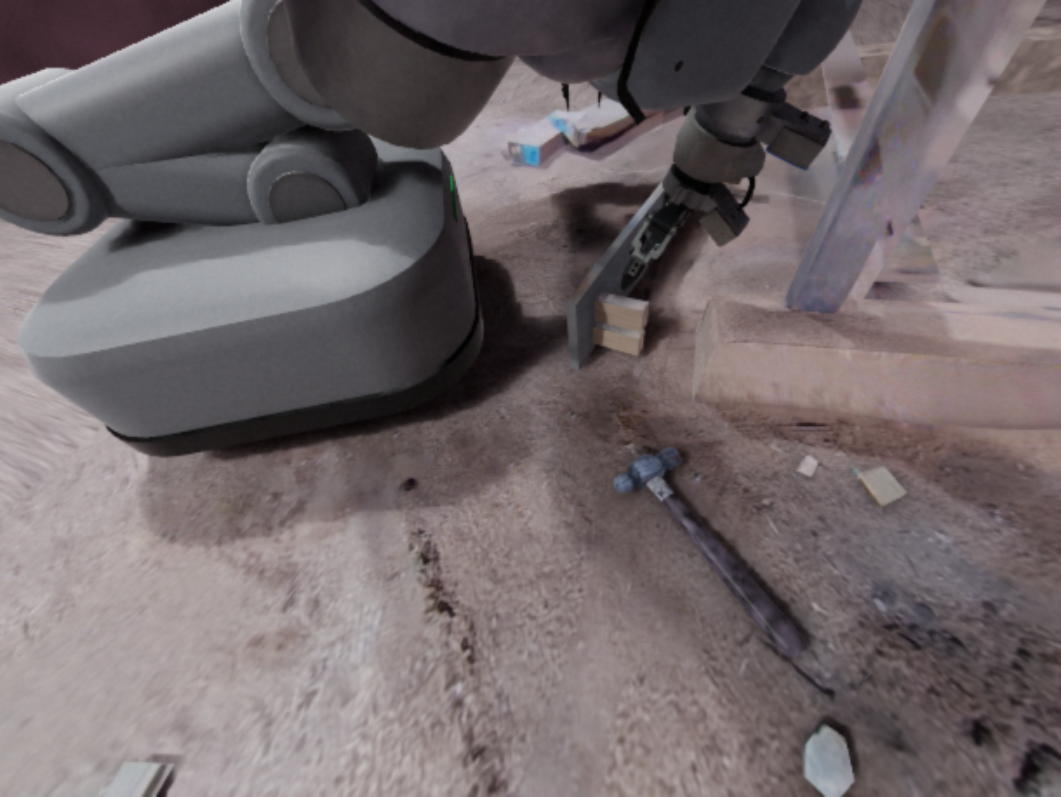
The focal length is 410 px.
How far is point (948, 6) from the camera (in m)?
0.317
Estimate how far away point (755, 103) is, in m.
0.372
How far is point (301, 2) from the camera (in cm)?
14.8
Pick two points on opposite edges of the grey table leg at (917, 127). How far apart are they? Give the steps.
Actual size ~ 8.6 cm
Opposite edges: (871, 99), (954, 150)
Size in pixels = sqrt((954 - 871)**2 + (150 - 99)**2) = 97 px
